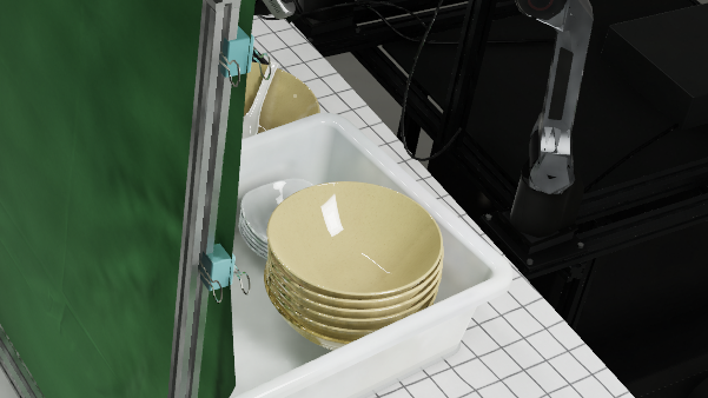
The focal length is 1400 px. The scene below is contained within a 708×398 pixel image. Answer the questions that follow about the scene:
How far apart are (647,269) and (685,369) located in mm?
238

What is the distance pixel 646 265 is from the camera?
2518 millimetres

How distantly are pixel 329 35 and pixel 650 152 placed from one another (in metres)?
0.572

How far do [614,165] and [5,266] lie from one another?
1.032 m

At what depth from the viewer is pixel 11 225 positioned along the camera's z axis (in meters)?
1.610

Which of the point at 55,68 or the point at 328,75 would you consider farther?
the point at 328,75

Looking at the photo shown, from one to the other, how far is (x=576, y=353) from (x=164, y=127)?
2.843 feet

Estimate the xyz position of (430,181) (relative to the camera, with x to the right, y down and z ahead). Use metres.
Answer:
(0.115, -0.026, 2.103)

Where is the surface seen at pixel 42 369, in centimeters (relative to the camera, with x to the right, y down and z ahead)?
(-36.6, 20.1, 165.4)

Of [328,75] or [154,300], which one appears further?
[328,75]

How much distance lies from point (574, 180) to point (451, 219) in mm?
227

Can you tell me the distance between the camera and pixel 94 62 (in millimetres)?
1267

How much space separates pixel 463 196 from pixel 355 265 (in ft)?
2.614

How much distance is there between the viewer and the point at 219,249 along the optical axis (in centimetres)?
113.9

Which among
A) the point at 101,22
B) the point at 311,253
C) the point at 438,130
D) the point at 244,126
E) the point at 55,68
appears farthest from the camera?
the point at 438,130

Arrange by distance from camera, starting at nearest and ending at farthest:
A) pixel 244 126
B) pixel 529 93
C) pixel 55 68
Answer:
pixel 55 68
pixel 244 126
pixel 529 93

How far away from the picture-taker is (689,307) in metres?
2.711

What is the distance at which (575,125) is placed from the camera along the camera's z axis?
7.692ft

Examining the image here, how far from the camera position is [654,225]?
212.9cm

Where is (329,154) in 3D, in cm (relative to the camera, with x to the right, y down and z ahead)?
(-3.5, -6.2, 195.8)

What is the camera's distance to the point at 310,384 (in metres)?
1.575

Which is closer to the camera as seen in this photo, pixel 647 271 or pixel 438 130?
pixel 438 130

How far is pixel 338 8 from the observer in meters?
2.379
